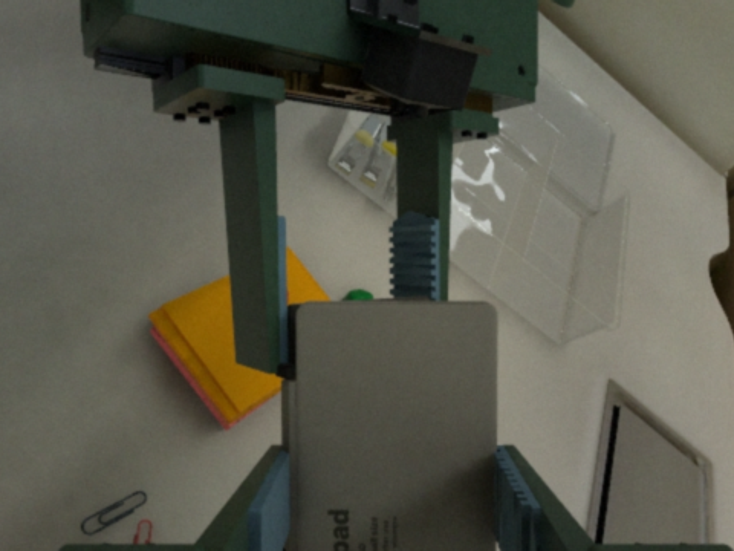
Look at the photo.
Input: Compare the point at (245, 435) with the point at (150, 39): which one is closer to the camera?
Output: The point at (150, 39)
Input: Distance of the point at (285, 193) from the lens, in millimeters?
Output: Approx. 503 mm
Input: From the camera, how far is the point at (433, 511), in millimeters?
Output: Approx. 181 mm
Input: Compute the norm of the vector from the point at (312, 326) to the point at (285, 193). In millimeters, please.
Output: Approx. 337 mm
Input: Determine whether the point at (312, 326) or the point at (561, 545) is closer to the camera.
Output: The point at (561, 545)
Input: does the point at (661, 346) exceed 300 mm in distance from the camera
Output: Yes
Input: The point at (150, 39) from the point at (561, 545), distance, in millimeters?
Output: Approx. 157 mm
